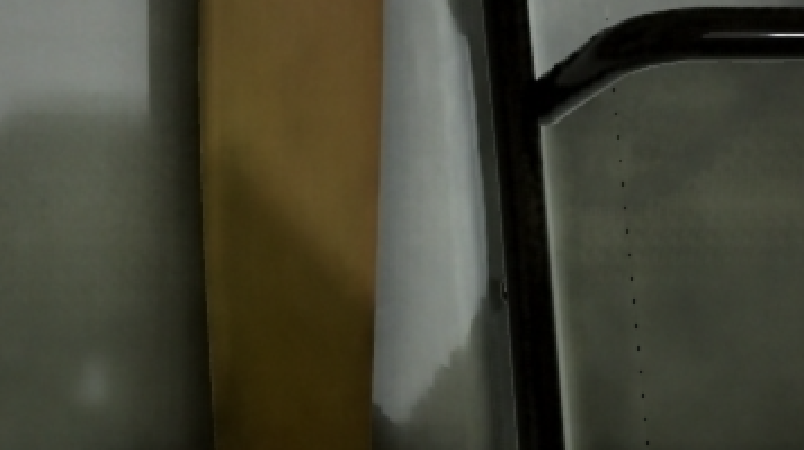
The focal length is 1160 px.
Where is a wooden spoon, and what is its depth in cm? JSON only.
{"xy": [262, 46], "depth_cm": 15.3}
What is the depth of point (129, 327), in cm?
15.8
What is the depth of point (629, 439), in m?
0.188
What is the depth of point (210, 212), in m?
0.150
